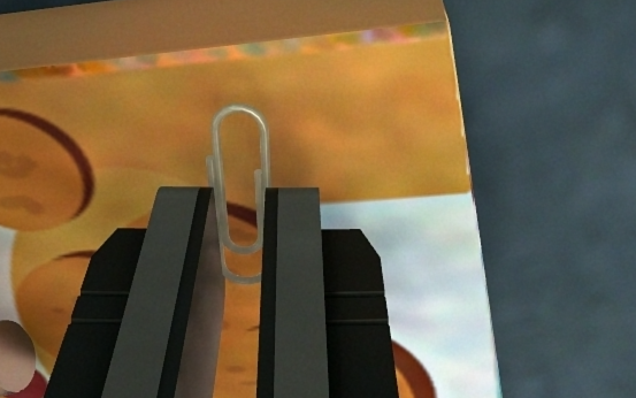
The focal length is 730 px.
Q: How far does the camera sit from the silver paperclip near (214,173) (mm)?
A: Depth: 89mm.
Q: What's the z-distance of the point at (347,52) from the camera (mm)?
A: Close to 90mm.
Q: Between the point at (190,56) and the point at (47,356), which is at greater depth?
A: The point at (47,356) is more distant.
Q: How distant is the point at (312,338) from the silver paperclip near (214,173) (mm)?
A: My estimate is 28mm.
